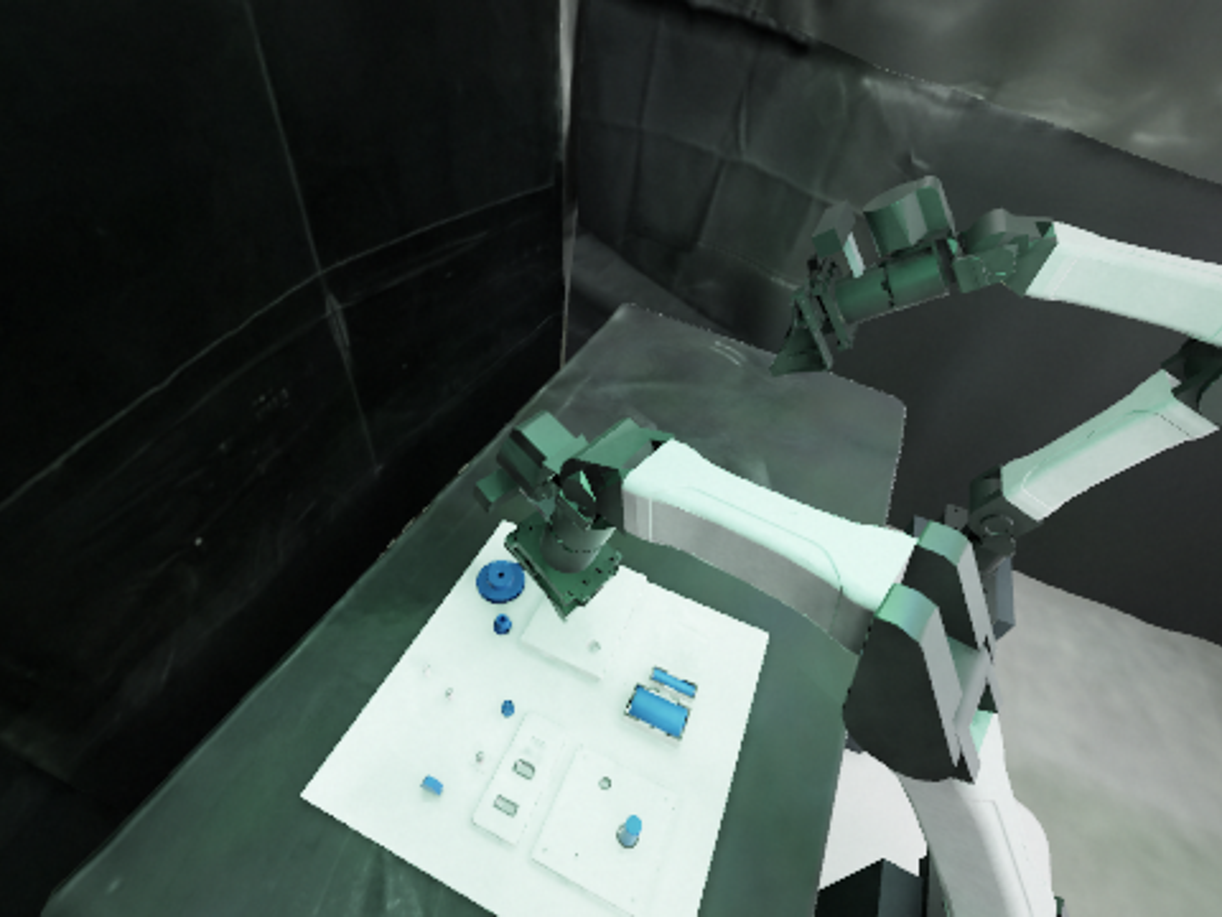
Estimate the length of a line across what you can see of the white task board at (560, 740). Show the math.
Actual span ≈ 38.4 cm
Edge pixels: (397, 664), (722, 816)
Apparent span = √((722 - 397)² + (816 - 664)²) = 359 px
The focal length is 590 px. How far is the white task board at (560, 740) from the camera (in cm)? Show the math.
Distance from the camera = focal length × actual span / apparent span = 590 × 38.4 / 359 = 63.1 cm
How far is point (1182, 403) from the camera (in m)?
0.577
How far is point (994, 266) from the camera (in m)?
0.567
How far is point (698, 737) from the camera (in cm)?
64.3
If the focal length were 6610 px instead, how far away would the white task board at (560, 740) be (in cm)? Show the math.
Distance from the camera = focal length × actual span / apparent span = 6610 × 38.4 / 359 = 707.0 cm
